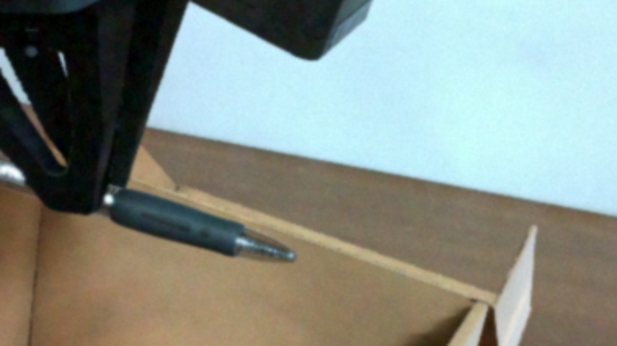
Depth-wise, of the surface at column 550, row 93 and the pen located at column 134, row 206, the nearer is the pen located at column 134, row 206.
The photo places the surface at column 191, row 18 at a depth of 69.5 cm.
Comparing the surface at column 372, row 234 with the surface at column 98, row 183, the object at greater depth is the surface at column 372, row 234.
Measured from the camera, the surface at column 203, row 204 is 41.1 cm away.
